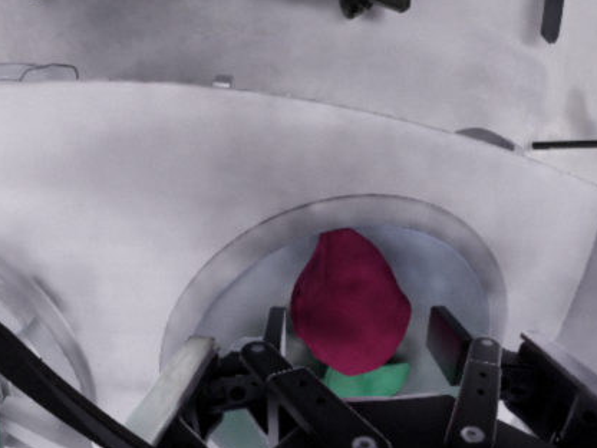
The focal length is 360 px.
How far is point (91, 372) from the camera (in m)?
0.133
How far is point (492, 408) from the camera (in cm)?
7.3
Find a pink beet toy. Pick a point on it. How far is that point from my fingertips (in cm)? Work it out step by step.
Where the fingertips would meet: pixel (356, 319), depth ≈ 16.9 cm
Pink beet toy: pixel (362, 295), depth ≈ 14.9 cm
Ahead = object depth - fingertip depth = 14.9 - 16.9 = -2.0 cm
Right of the fingertips ≈ -0.2 cm
Down from the fingertips ≈ -1.5 cm
Total distance = sqrt(ahead^2 + right^2 + down^2) = sqrt((-2.0)^2 + (-0.2)^2 + (-1.5)^2) = 2.5 cm
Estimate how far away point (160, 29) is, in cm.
44.7
